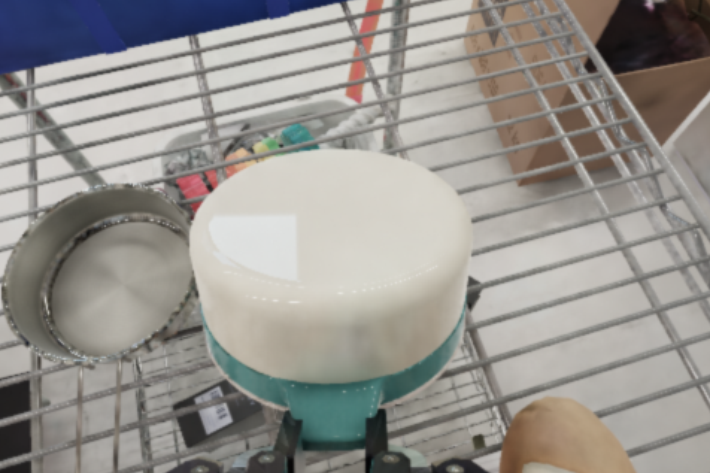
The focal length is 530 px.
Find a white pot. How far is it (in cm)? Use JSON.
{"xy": [369, 276], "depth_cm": 18.9}
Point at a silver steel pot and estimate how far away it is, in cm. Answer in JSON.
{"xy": [69, 303], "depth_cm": 29.1}
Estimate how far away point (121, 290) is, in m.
0.294
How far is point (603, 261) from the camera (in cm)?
107.4
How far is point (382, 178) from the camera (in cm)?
24.5
